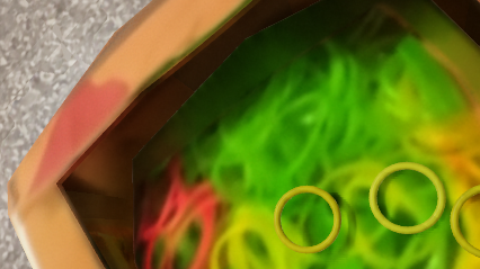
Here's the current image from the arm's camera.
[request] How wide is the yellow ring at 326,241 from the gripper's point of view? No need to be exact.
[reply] roughly 0.02 metres
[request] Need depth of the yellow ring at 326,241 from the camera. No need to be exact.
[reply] roughly 0.15 metres
